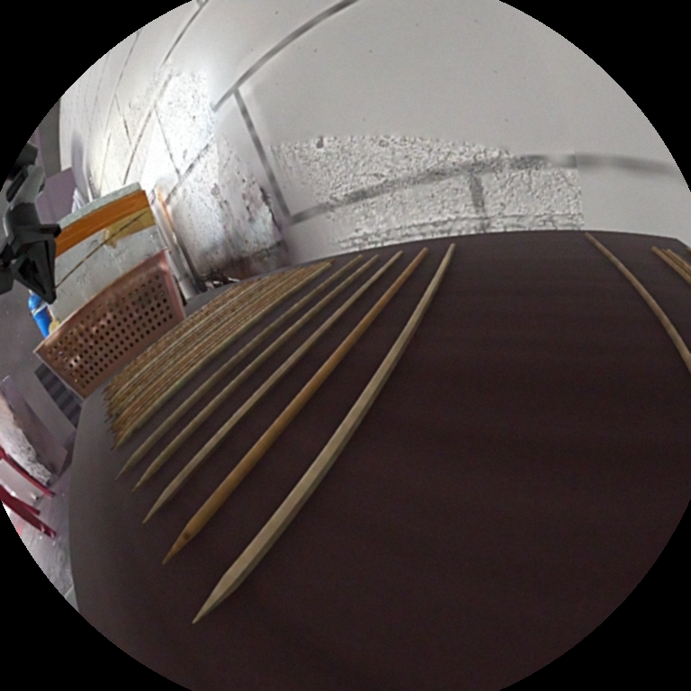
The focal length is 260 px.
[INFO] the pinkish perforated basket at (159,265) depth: 0.272 meters
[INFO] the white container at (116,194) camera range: 0.302 meters
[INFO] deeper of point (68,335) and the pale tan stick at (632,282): Point (68,335)
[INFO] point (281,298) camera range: 0.189 meters
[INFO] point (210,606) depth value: 0.029 meters
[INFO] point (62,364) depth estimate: 0.202 meters
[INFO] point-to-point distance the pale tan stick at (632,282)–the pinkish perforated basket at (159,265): 0.435 meters
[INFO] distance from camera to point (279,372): 0.099 meters
